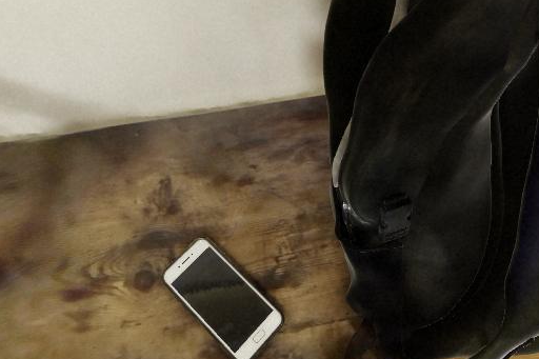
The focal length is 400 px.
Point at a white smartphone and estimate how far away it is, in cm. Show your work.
Pixel: (207, 282)
Edges: (178, 255), (266, 344)
Size in the image = sqrt((266 - 178)^2 + (344 - 255)^2) = 125 px
Physical size: about 14.1 cm
Distance from the camera = focal length * physical size / size in the image = 400 * 14.1 / 125 = 45.1 cm
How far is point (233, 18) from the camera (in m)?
0.444
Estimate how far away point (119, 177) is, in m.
0.515
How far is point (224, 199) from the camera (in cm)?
50.2
